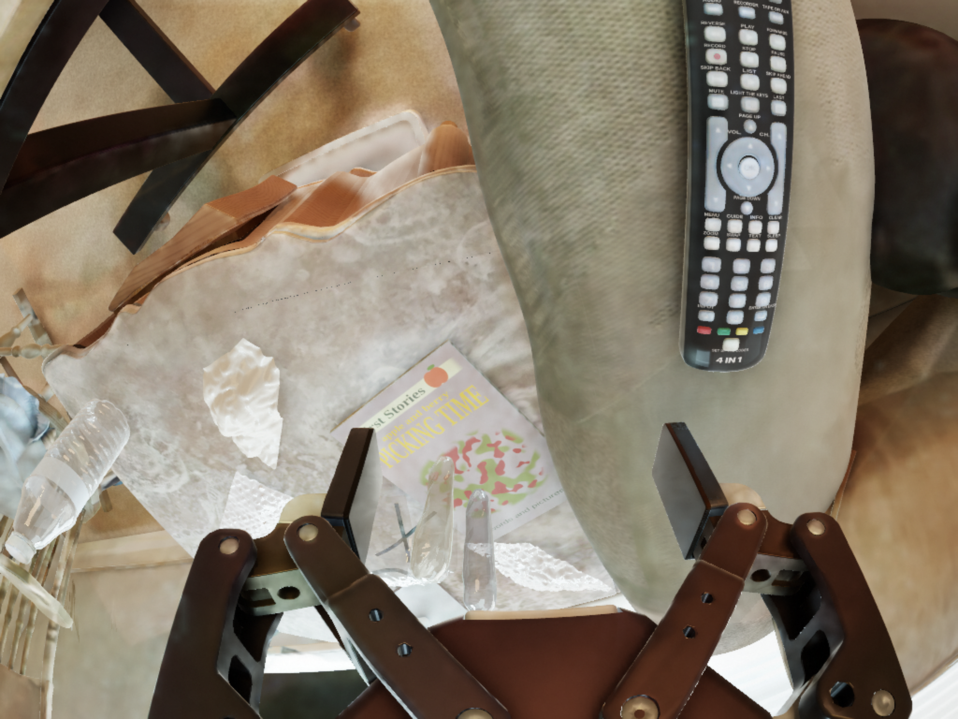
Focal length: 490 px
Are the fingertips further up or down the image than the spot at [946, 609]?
up
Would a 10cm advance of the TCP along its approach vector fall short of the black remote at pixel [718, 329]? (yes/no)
no
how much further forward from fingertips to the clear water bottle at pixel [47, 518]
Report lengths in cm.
7.0cm
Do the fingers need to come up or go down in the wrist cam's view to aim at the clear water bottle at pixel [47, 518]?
down
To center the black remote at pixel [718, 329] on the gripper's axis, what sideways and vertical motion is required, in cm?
9.8cm to the right, then 0.7cm up
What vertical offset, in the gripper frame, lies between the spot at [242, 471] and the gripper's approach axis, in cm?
24.2cm down
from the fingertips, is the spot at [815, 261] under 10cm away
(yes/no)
no
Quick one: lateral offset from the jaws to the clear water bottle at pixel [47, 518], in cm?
39.5cm to the left
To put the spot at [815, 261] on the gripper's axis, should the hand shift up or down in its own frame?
up
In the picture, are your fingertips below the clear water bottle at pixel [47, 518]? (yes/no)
no
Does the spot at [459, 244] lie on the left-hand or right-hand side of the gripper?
left
